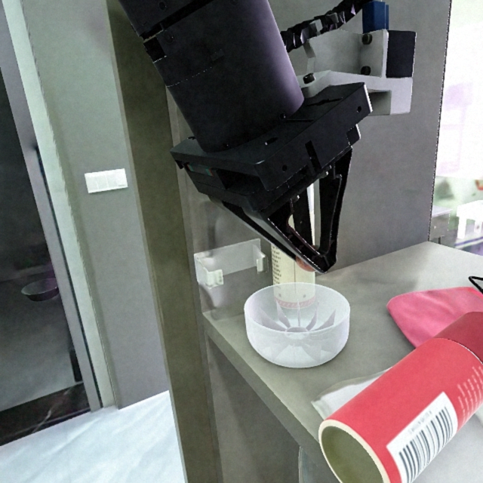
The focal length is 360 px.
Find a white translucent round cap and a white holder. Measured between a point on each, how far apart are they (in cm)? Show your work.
White translucent round cap: pixel (318, 315), depth: about 27.4 cm
White holder: pixel (209, 267), depth: about 29.3 cm
Difference across the image: about 9.0 cm
Depth difference = 29.3 - 27.4 = 1.9 cm
Total distance = sqrt(difference across the image^2 + depth difference^2) = sqrt(9.0^2 + 1.9^2) = 9.2 cm
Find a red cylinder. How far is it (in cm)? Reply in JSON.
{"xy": [450, 384], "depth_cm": 15.7}
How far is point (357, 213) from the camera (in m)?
0.357
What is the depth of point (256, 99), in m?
0.154
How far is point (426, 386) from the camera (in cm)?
15.4
